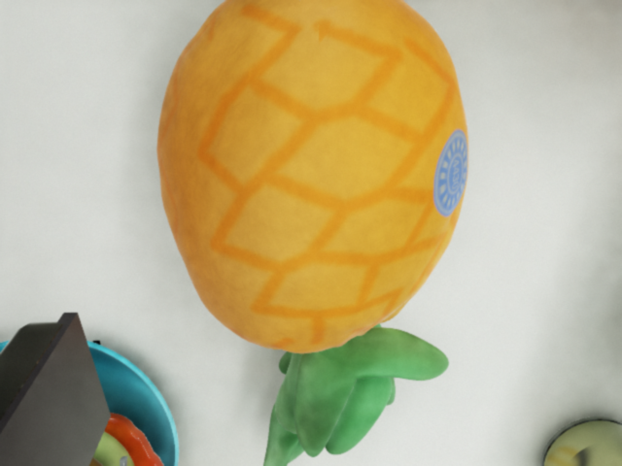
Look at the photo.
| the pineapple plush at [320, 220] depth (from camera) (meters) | 0.10 |
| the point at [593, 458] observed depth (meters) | 0.19 |
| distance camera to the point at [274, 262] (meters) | 0.10 |
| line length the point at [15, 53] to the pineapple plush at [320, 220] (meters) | 0.14 |
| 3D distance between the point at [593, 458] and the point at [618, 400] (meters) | 0.03 |
